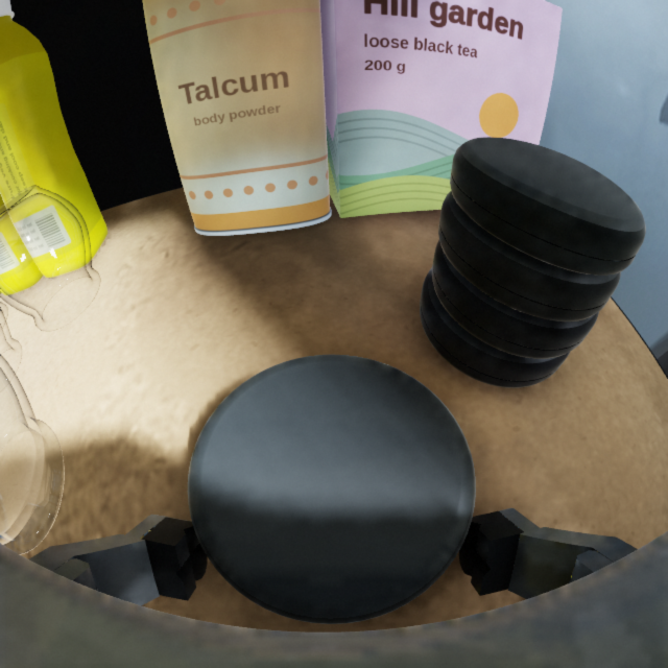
The displacement from the fingertips to the tan powder container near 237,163 in the end-effector frame is 57 millimeters to the left, 168 millimeters up and 83 millimeters forward.
Getting the TCP in line with the clear cup near 47,259 takes 155 millimeters to the left and 103 millimeters up.
Looking down the gripper's axis, the fingertips are behind the clear cup near 47,259 by 44 millimeters.
